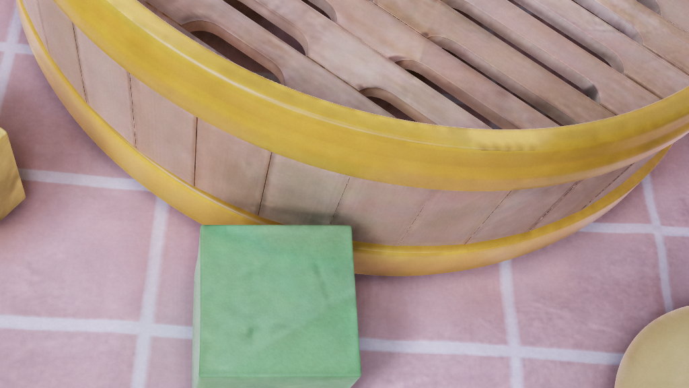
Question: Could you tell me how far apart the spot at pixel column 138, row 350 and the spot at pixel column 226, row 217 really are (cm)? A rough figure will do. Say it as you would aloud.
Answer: four centimetres

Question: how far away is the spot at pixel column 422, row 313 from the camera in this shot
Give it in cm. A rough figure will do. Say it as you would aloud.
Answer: twenty-one centimetres

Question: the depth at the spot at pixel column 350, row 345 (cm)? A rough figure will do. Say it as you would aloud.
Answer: seventeen centimetres

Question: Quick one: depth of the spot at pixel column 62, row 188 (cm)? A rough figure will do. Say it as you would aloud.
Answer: twenty-one centimetres

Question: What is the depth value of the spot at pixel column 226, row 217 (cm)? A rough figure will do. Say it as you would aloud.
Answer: twenty centimetres

